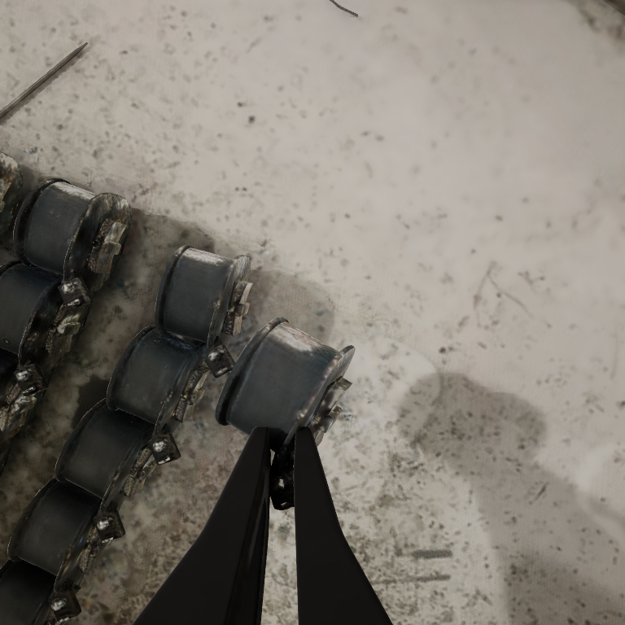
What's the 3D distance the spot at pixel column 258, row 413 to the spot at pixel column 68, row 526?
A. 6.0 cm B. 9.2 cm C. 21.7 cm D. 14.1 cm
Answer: B
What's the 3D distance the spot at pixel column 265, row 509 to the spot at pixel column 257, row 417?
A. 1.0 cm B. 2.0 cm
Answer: B
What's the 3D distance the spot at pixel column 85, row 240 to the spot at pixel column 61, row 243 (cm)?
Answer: 0.7 cm
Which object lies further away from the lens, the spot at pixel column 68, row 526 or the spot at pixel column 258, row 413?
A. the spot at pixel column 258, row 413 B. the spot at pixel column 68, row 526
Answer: B
